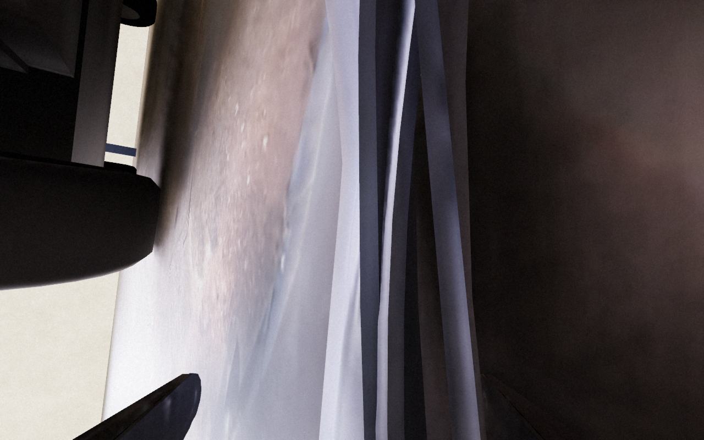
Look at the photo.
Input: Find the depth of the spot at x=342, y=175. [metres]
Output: 0.11
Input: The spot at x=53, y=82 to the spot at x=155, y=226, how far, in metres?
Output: 0.64
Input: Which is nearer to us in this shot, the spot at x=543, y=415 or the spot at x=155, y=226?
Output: spot at x=543, y=415
